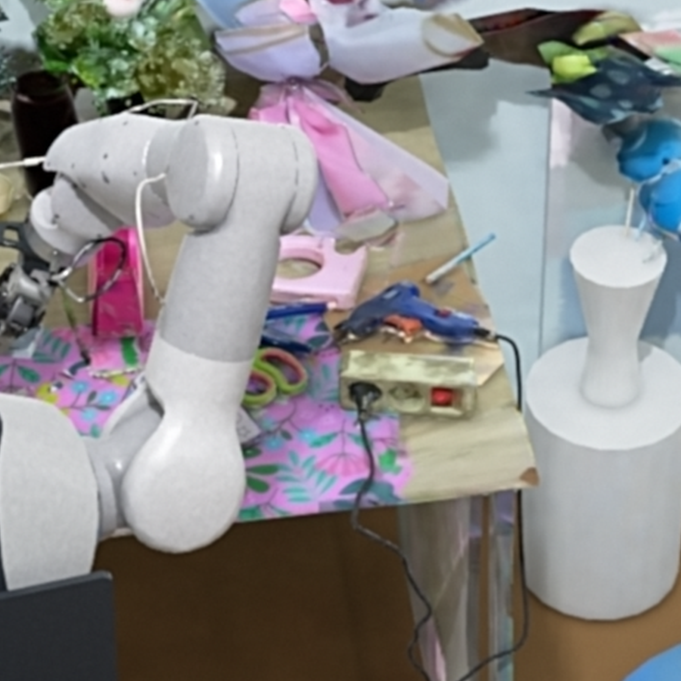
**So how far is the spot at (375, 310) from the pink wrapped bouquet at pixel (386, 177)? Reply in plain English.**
Measured point to point, the spot at (375, 310) and the pink wrapped bouquet at pixel (386, 177) are 20cm apart.

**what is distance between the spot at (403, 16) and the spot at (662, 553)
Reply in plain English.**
From the spot at (403, 16) to the spot at (662, 553) it is 102cm.

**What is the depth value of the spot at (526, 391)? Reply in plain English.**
Measured from the camera, the spot at (526, 391) is 384cm away.

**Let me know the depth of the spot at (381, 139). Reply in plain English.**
Judging by eye, the spot at (381, 139) is 335cm from the camera.

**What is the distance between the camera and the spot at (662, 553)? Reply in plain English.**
Along the camera's viewing axis, the spot at (662, 553) is 393cm out.

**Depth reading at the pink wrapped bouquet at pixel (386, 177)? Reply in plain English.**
The pink wrapped bouquet at pixel (386, 177) has a depth from the camera of 335cm.

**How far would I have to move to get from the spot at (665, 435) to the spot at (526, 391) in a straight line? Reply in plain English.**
The Euclidean distance from the spot at (665, 435) to the spot at (526, 391) measures 20cm.

